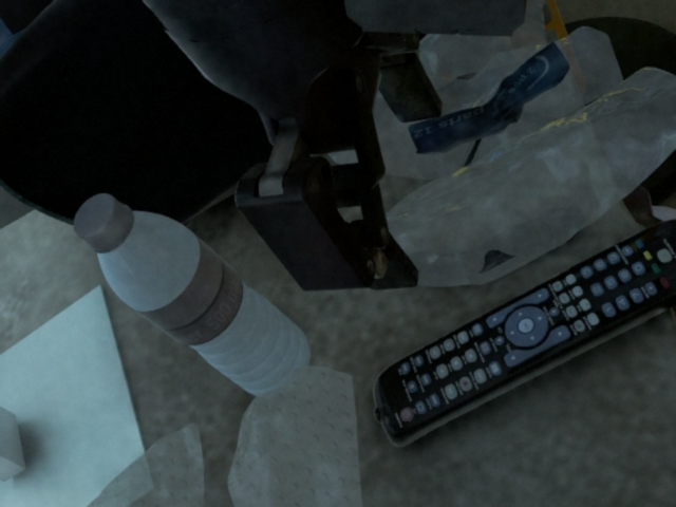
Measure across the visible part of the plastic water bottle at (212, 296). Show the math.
Actual size ≈ 5.4 cm
Endpoints: (176, 340), (235, 270)
Size in the image = sqrt((235 - 176)^2 + (340 - 270)^2) = 92 px
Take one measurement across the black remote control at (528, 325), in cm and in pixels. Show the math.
Actual size ≈ 4.7 cm
Endpoints: (514, 297), (551, 368)
Size in the image = sqrt((551 - 514)^2 + (368 - 297)^2) = 80 px
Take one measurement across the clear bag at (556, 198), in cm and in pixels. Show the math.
Actual size ≈ 7.4 cm
Endpoints: (522, 135), (576, 236)
Size in the image = sqrt((576 - 522)^2 + (236 - 135)^2) = 115 px
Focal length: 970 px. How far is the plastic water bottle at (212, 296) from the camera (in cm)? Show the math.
Distance from the camera = focal length * actual size / size in the image = 970 * 5.4 / 92 = 56.9 cm
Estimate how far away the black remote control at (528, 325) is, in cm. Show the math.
Distance from the camera = focal length * actual size / size in the image = 970 * 4.7 / 80 = 57.0 cm
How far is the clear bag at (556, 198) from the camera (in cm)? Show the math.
Distance from the camera = focal length * actual size / size in the image = 970 * 7.4 / 115 = 62.4 cm
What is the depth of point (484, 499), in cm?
54.3
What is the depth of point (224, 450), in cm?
64.1
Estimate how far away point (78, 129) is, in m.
0.659
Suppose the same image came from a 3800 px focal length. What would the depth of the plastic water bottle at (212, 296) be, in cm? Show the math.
Distance from the camera = focal length * actual size / size in the image = 3800 * 5.4 / 92 = 223.0 cm
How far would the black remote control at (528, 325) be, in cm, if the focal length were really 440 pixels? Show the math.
Distance from the camera = focal length * actual size / size in the image = 440 * 4.7 / 80 = 25.9 cm
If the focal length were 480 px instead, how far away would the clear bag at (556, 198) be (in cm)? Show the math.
Distance from the camera = focal length * actual size / size in the image = 480 * 7.4 / 115 = 30.9 cm
